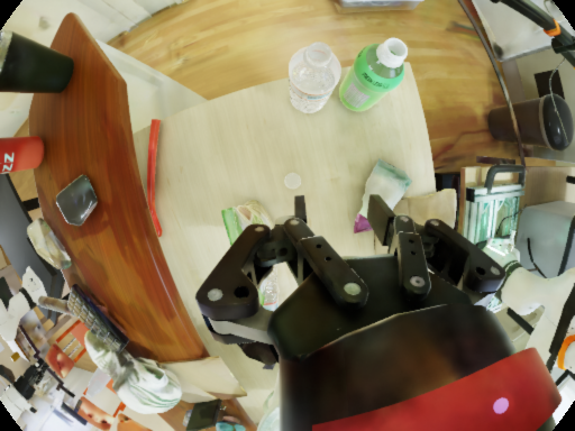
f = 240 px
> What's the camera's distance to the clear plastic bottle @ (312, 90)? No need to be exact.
25 cm.
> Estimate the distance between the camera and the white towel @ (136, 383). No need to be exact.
30 cm.
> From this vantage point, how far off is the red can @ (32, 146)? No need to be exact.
24 cm.
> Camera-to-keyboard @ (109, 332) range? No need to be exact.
31 cm.
